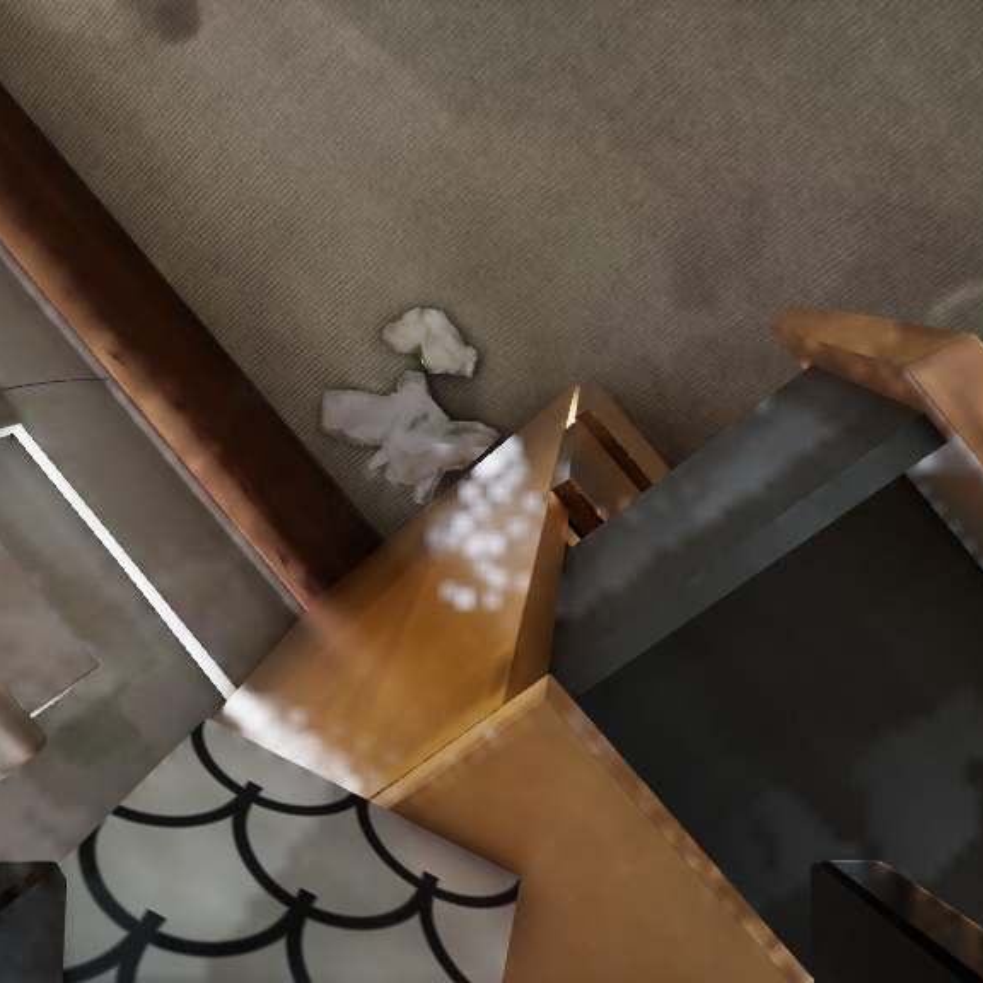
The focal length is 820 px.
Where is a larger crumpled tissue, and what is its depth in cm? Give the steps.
Location: (386, 420)
Opposite edges: (371, 469), (430, 391)
Size in pixels = √((430 - 371)² + (469 - 391)²) = 98 px
Actual size ≈ 12.0 cm
Depth = focal length × actual size / size in pixels = 820 × 12.0 / 98 = 100.4 cm
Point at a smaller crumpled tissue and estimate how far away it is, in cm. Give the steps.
Location: (432, 335)
Opposite edges: (398, 317), (474, 367)
Size in pixels = √((474 - 398)² + (367 - 317)²) = 91 px
Actual size ≈ 10.9 cm
Depth = focal length × actual size / size in pixels = 820 × 10.9 / 91 = 98.2 cm
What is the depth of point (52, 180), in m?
1.06
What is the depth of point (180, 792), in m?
0.22
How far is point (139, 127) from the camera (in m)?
1.01
